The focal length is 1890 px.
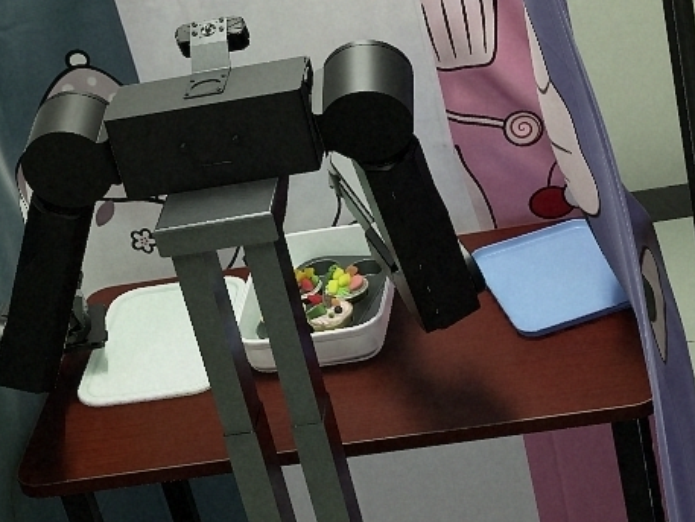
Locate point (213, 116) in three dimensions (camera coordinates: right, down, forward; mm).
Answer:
(-170, -183, 2412)

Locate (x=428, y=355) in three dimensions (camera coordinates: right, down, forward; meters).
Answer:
(0.127, 0.148, 2.977)

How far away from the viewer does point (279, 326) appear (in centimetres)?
245.6

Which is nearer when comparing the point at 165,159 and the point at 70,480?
the point at 165,159

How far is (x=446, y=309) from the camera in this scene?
2.669 m

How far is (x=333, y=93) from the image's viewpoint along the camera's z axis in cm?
240.0

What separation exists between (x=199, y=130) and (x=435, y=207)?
344 mm

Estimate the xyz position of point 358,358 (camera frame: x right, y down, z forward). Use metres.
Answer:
(0.017, 0.154, 2.989)

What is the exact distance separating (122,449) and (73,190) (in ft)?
1.879

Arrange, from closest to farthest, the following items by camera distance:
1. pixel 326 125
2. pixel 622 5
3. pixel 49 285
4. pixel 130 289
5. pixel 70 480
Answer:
1. pixel 326 125
2. pixel 49 285
3. pixel 70 480
4. pixel 130 289
5. pixel 622 5

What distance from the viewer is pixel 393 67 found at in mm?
2422

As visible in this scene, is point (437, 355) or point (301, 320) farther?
point (437, 355)

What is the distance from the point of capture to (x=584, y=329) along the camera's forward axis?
2.943 meters

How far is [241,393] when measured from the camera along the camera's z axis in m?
2.512

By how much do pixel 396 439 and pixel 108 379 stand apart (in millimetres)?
566

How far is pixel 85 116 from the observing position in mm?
2486

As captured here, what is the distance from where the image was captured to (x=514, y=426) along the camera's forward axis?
9.085 feet

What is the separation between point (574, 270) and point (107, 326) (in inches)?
31.76

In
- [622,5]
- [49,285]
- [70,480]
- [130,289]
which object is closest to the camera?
[49,285]

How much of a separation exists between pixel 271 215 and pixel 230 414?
0.316m

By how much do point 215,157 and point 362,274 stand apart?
83.2 centimetres

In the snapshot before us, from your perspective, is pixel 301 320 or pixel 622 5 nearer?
pixel 301 320

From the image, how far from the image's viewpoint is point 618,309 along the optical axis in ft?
9.725
